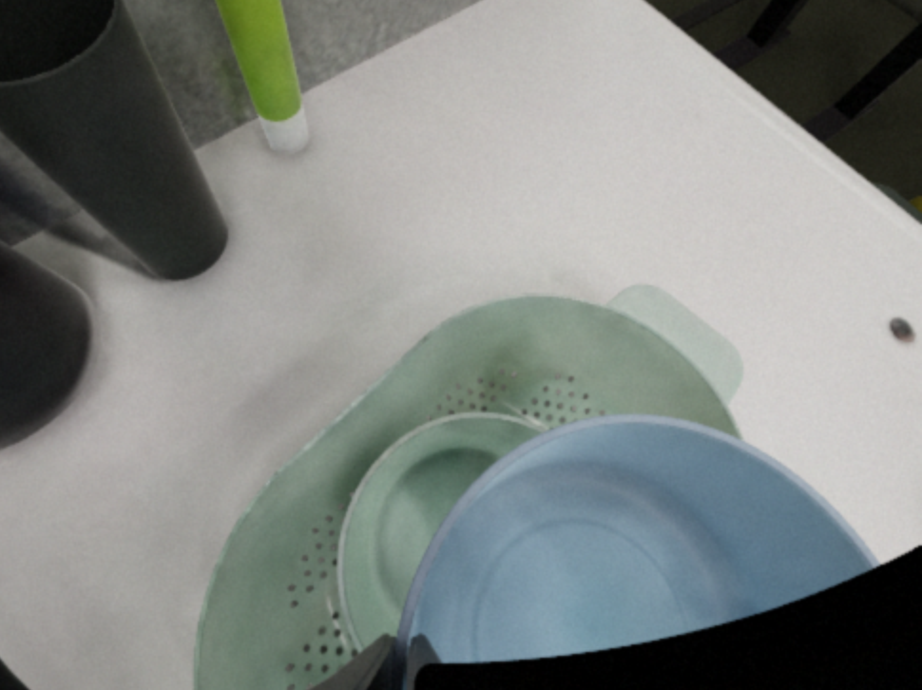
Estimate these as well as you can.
The forward offset of the tall black cup @ (86,109) from the gripper's fingertips along the gripper's axis is 14.9cm.
The forward offset of the lime green tube @ (259,46) from the gripper's fingertips along the gripper's axis is 26.6cm.
In its own frame, the gripper should go toward the tall black cup @ (86,109) by 14.0cm to the left and 11.9cm up.
Aiming the tool tip at the lime green tube @ (259,46) without moving forward requires 10.2cm to the left and 16.5cm up.
